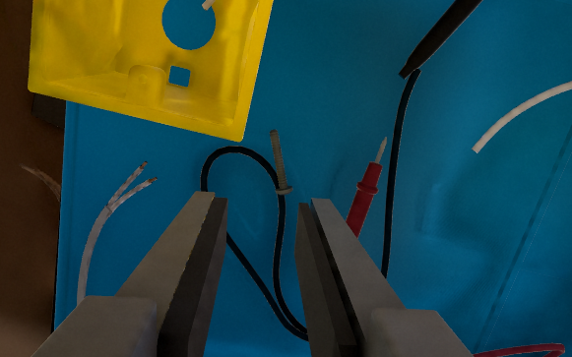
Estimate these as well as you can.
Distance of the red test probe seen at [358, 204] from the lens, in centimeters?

16.8 cm

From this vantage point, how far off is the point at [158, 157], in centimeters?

17.2 cm

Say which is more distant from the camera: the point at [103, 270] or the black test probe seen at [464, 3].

the point at [103, 270]

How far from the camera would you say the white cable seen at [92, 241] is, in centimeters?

17.8 cm

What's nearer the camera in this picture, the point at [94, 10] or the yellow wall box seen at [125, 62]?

the point at [94, 10]

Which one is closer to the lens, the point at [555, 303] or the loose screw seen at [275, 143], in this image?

the loose screw seen at [275, 143]

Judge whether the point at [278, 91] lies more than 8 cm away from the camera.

yes

